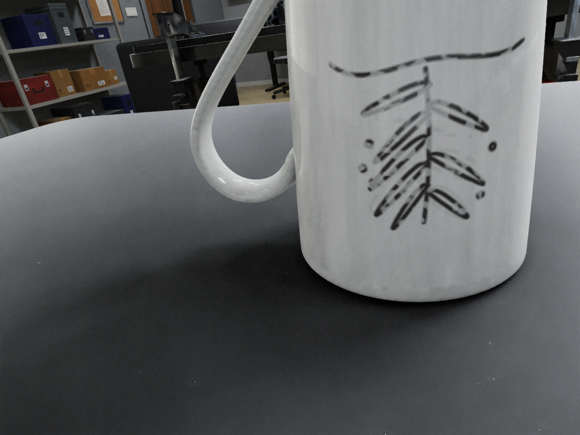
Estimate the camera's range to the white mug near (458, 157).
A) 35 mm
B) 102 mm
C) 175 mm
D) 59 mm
B
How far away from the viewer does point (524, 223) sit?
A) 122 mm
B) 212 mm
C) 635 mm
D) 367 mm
A
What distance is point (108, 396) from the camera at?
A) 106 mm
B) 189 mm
A
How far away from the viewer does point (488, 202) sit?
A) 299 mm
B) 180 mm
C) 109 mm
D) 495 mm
C
